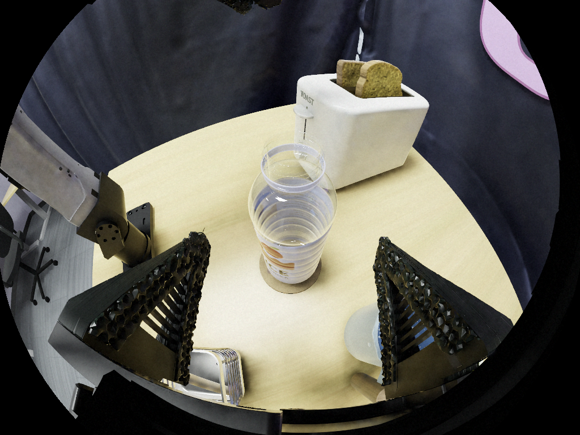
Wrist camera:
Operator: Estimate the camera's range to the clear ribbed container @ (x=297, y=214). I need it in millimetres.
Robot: 134 millimetres
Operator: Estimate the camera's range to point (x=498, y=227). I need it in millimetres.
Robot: 398 millimetres
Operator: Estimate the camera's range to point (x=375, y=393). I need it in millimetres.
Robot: 123 millimetres
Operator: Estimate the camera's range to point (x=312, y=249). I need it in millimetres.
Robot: 173 millimetres
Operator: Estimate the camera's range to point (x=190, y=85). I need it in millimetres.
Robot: 592 millimetres
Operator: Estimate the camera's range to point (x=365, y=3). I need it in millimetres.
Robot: 354 millimetres
